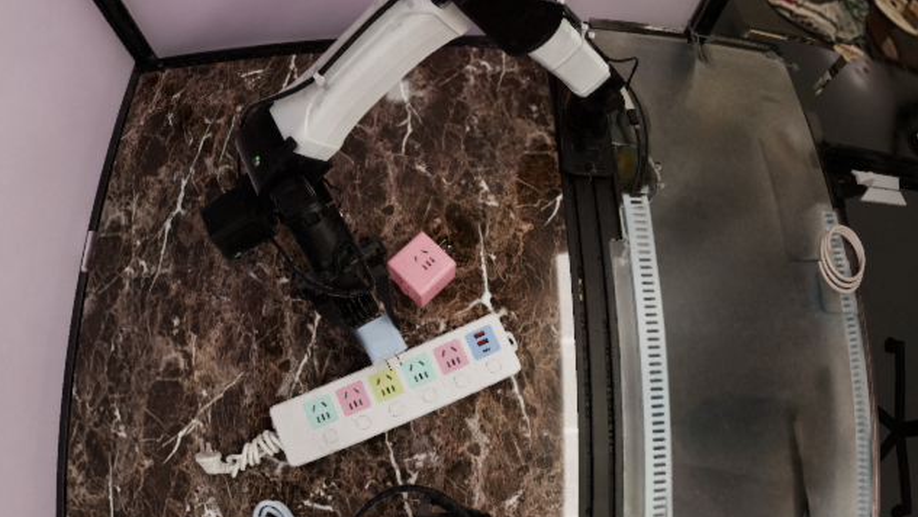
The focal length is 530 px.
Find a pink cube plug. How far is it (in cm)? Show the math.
Position in the image: (422, 270)
Endpoints: (406, 245), (443, 285)
Size in the image = √((443 - 406)² + (285 - 245)²) = 54 px
True size ≈ 6.9 cm
Distance = focal length · true size / size in the image = 530 · 6.9 / 54 = 67.7 cm
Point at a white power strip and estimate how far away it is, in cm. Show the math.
Position in the image: (360, 397)
Endpoints: (345, 376), (371, 436)
Size in the image = √((371 - 345)² + (436 - 376)²) = 65 px
True size ≈ 7.8 cm
Distance = focal length · true size / size in the image = 530 · 7.8 / 65 = 63.6 cm
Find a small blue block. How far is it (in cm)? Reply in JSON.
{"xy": [376, 333], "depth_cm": 57.8}
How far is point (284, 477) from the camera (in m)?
0.615
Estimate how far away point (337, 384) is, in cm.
61.7
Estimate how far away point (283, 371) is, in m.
0.656
